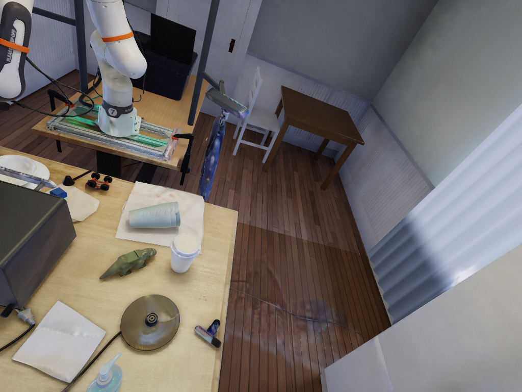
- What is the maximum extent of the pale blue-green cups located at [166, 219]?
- 158 millimetres
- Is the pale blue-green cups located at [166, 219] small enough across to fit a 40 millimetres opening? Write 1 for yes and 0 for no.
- 0
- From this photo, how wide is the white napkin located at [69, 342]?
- 143 millimetres
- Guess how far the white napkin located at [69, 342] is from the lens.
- 628 millimetres
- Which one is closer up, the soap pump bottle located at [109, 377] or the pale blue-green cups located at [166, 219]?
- The soap pump bottle
